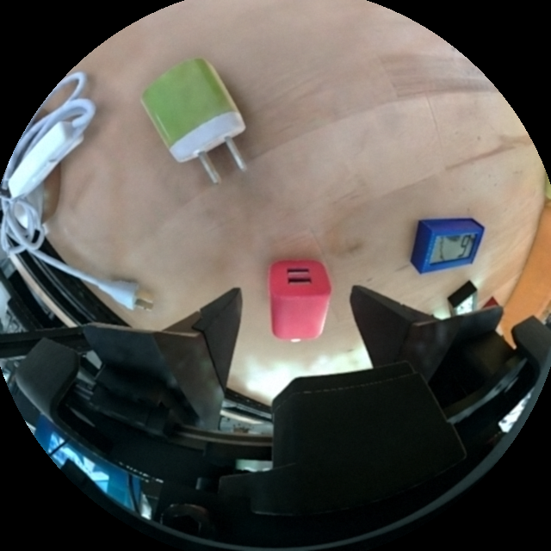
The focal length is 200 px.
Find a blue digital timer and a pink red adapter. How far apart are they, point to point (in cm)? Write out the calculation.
Blue digital timer: at (434, 236), depth ≈ 9.2 cm
Pink red adapter: at (294, 311), depth ≈ 10.1 cm
Offset across the image ≈ 9.5 cm
Depth offset = 10.1 − 9.2 = 0.9 cm
Distance = √(offset across the image² + depth offset²) = √(9.5² + 0.9²) = 9.5 cm
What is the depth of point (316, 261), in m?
0.118
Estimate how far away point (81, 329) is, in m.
0.117
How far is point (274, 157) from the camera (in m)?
0.084
